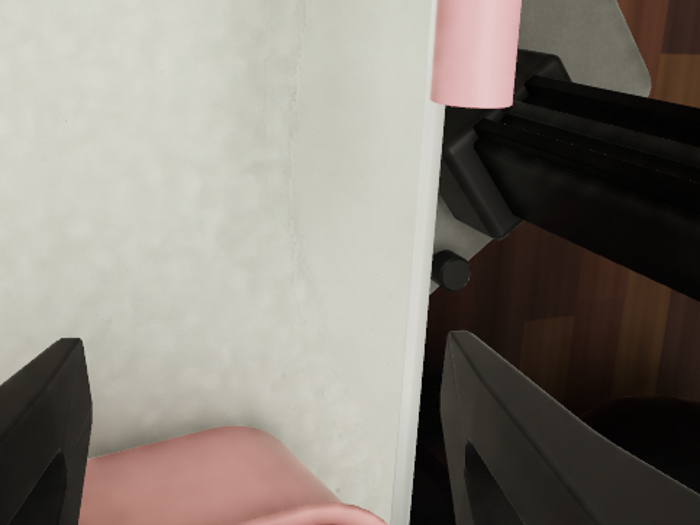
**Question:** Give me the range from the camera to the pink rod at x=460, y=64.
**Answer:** about 16.1 cm

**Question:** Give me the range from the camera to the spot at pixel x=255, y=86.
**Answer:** about 26.8 cm

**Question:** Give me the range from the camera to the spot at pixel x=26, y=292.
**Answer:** about 25.9 cm

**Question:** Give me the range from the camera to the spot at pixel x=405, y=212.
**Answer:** about 30.9 cm

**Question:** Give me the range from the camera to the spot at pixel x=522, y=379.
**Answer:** about 9.7 cm

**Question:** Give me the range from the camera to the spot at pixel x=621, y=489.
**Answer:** about 7.4 cm

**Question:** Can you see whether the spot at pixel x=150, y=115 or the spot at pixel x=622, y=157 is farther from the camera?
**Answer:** the spot at pixel x=622, y=157

